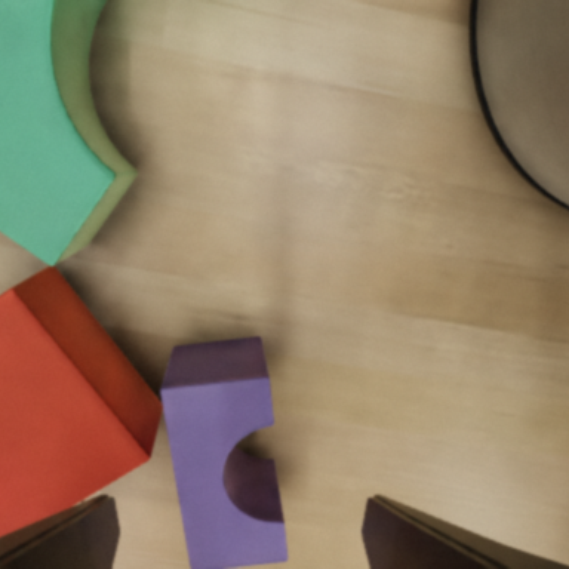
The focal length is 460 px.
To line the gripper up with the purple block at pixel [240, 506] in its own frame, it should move 0.1 cm to the right and 6.1 cm down.
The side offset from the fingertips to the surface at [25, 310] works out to 6.7 cm to the left.
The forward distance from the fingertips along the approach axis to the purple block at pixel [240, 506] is 4.9 cm.
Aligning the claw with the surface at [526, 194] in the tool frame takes 10.8 cm to the right and 3.5 cm up.
